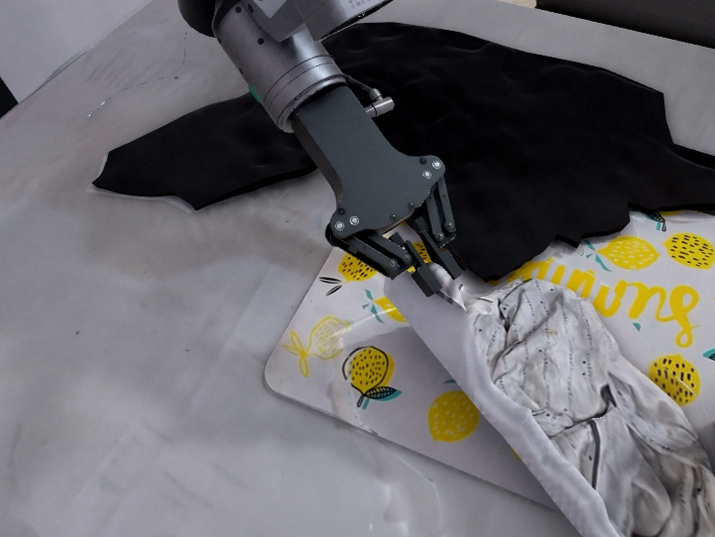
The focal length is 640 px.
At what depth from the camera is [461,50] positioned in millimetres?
736

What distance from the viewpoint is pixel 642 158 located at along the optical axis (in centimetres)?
59.3

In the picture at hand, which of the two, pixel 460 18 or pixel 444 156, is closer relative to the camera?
pixel 444 156

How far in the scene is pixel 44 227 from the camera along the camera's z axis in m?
0.659

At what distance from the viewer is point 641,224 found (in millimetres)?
565

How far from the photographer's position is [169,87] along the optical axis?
2.529 ft

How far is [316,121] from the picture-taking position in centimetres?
41.7

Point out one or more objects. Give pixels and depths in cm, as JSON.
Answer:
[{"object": "white shirt", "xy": [631, 468], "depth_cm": 43.9}]

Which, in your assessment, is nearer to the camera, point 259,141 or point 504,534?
point 504,534

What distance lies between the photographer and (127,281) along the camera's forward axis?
60.5 cm

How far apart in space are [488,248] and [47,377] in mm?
390

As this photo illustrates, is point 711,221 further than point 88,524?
Yes

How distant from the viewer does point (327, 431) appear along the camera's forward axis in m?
0.493

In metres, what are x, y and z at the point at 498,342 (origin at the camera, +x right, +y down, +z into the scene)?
(0.112, 0.059, 0.508)

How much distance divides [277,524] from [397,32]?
573 millimetres

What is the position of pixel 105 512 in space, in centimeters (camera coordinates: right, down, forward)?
(-18.4, 17.9, 47.9)

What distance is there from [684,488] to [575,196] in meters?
0.261

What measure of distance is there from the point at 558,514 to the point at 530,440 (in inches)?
3.34
